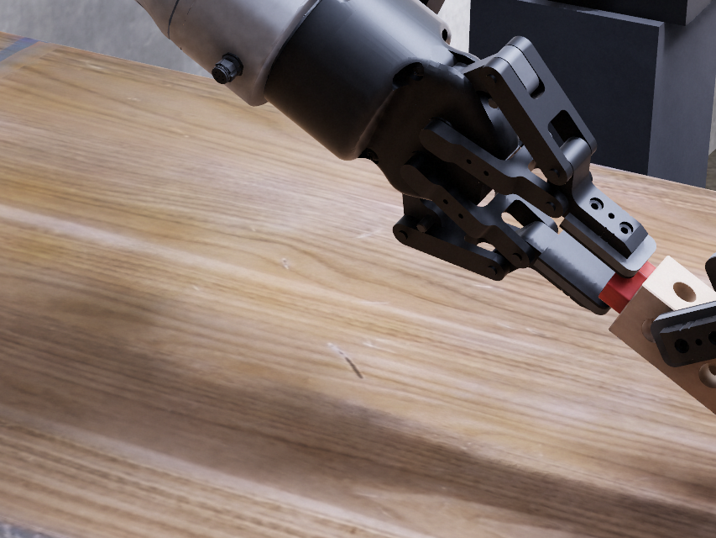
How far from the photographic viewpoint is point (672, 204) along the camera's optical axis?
1.236 meters

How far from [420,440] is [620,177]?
31.2cm

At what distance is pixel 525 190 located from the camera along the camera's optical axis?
92.1cm

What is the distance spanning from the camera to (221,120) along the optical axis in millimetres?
1332

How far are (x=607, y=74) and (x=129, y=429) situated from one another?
0.608 metres

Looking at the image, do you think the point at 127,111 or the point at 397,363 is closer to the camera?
the point at 397,363

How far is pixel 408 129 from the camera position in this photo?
37.17 inches

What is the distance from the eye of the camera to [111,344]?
1088mm

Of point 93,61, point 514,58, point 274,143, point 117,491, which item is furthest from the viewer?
point 93,61

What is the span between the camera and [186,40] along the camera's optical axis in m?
0.945

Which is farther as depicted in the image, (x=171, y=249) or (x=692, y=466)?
(x=171, y=249)

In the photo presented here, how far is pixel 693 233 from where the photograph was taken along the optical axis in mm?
1204

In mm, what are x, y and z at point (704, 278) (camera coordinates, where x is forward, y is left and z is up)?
(1157, -183, -5)

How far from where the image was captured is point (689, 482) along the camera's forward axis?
98.3 cm

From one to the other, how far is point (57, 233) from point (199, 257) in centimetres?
8.3

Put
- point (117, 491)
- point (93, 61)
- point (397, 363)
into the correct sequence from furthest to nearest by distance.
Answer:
1. point (93, 61)
2. point (397, 363)
3. point (117, 491)

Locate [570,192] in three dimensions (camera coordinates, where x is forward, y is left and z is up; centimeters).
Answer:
(91.3, -8.8, 3.2)

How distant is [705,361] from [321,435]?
0.194 meters

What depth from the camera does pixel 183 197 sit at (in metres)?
1.236

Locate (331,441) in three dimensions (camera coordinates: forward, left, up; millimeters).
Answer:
(1010, 12, -79)

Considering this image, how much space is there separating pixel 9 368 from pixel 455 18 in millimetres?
1500

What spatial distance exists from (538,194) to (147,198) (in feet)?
1.218

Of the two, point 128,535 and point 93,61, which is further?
point 93,61
